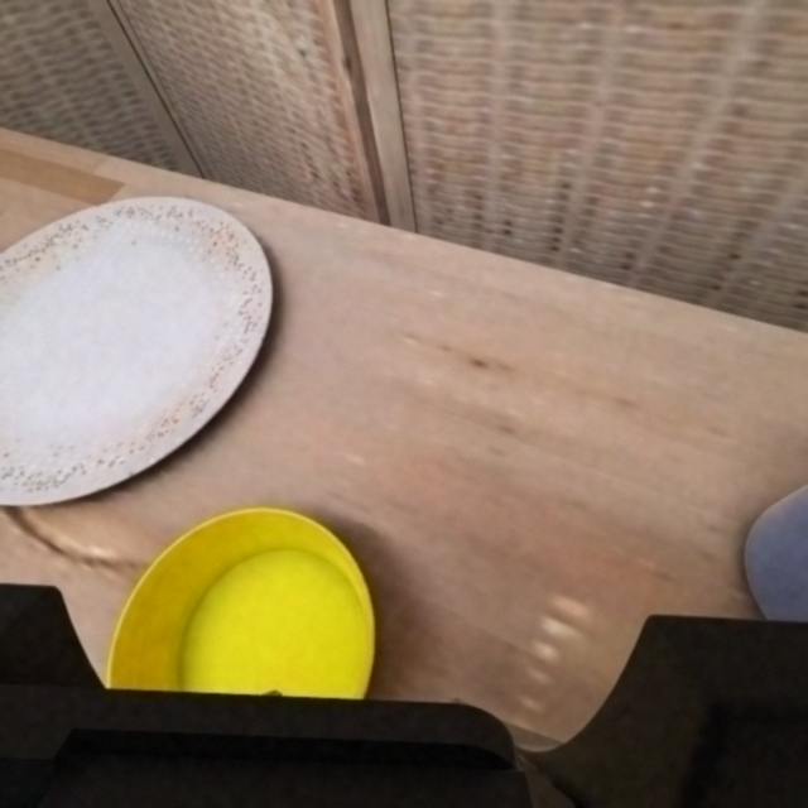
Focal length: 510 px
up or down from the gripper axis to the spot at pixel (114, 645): down
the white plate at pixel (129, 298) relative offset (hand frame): left 19.0 centimetres / up 8.0 centimetres / forward 27.5 centimetres
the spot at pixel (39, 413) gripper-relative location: left 22.8 centimetres / up 1.3 centimetres / forward 21.0 centimetres
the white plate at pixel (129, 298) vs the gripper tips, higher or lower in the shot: higher
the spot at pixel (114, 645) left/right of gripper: left
